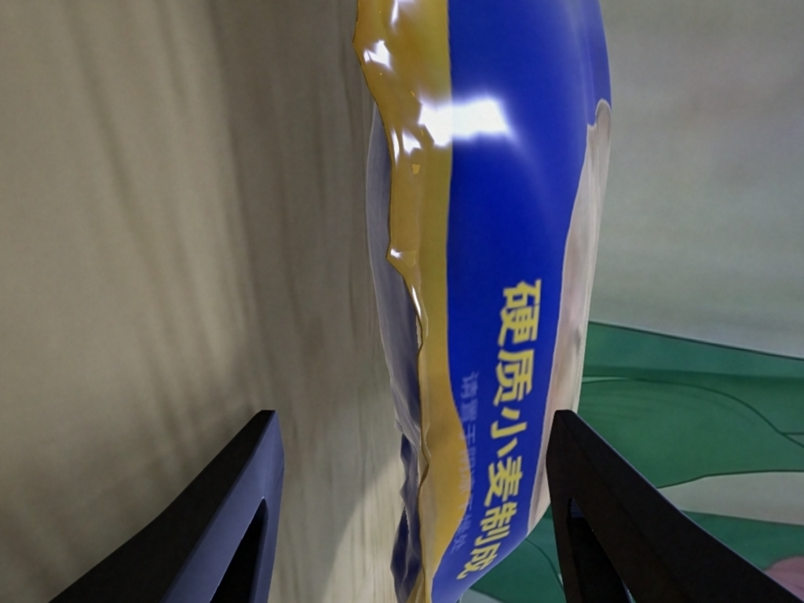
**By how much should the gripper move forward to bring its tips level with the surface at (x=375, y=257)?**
3.1 centimetres

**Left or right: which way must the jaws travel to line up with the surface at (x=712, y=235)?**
Right

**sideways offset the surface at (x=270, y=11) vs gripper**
Left by 2.2 centimetres

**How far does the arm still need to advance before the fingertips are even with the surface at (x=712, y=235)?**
30.5 centimetres

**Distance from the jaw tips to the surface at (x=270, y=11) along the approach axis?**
2.1 centimetres

